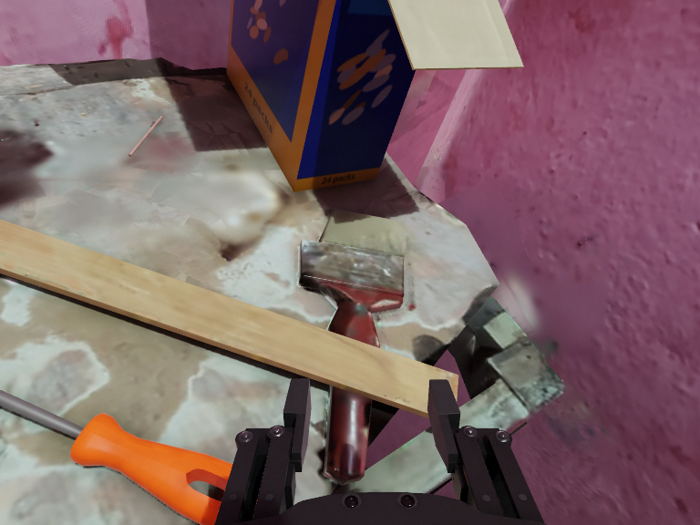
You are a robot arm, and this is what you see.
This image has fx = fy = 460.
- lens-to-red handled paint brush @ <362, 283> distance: 0.374 m
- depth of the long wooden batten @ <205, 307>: 0.318 m
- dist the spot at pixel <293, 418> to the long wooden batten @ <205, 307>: 0.177 m
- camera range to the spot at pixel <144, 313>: 0.304 m
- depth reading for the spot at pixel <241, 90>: 0.522 m
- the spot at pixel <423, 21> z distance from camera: 0.280 m
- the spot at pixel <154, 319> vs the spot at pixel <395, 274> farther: The spot at pixel <395, 274>
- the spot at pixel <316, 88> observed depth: 0.369 m
